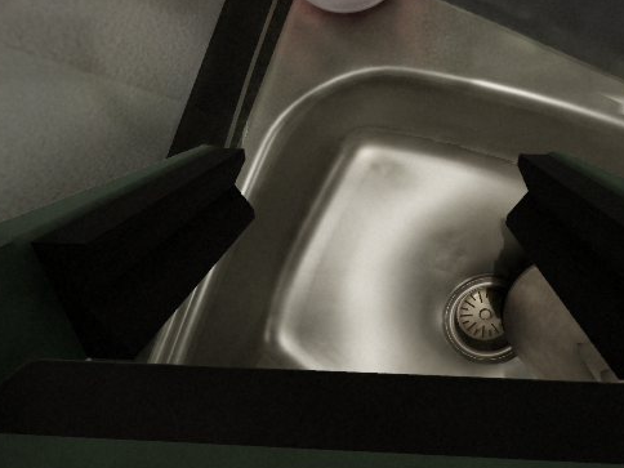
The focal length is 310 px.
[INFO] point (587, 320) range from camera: 4.7 cm
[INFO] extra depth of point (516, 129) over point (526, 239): 14.6 cm
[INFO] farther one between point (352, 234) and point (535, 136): point (352, 234)
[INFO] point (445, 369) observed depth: 41.3 cm
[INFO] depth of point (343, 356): 43.4 cm
